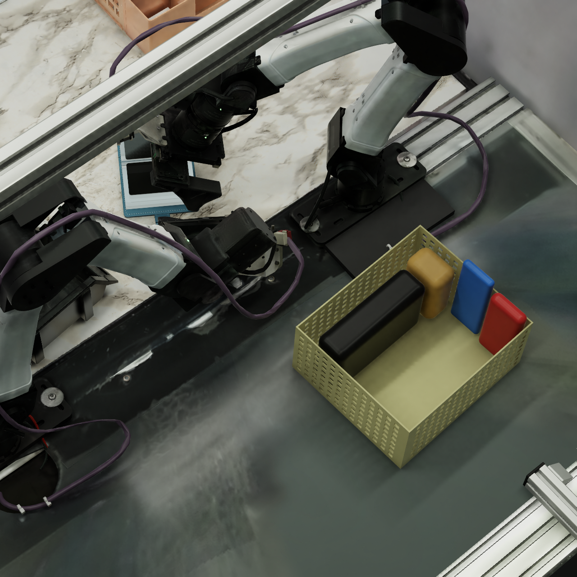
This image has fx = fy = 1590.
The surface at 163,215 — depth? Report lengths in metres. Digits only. 2.20
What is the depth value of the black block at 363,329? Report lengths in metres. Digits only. 2.01
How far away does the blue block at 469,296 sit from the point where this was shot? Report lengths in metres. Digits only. 2.07
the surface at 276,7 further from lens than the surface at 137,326 Nope.
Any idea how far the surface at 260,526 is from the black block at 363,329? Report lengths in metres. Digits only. 0.28
